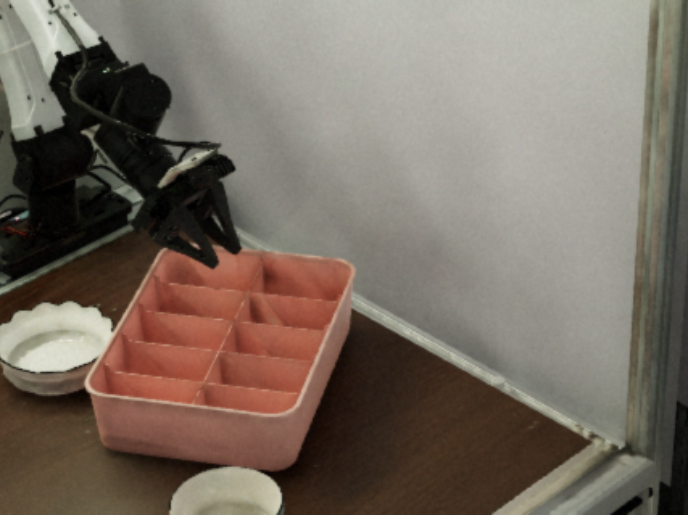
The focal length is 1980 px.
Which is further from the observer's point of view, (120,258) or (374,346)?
(120,258)

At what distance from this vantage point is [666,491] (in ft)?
10.592

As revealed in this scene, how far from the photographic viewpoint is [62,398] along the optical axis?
7.290 ft

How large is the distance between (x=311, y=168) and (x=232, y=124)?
145 mm

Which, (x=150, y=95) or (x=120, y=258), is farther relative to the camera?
(x=120, y=258)

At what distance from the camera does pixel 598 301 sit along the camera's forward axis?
84.42 inches

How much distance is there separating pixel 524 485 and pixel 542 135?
36.9 cm

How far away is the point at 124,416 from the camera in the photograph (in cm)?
209.7

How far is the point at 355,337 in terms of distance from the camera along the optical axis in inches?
90.71

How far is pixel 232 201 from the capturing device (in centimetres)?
258.2

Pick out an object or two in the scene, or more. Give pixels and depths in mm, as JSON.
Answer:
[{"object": "white round container", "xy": [66, 332], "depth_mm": 2312}, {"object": "pink compartment box", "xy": [255, 380], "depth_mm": 2182}]

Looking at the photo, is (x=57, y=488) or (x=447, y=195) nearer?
(x=57, y=488)

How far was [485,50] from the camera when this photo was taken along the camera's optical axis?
2112 millimetres

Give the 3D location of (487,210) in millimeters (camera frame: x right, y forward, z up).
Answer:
(160, 2217, 53)

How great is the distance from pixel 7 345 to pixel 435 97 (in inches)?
22.22

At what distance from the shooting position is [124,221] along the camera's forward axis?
2526 mm

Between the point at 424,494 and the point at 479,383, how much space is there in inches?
7.98

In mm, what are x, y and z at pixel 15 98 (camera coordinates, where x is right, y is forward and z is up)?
(-395, 2380, 191)
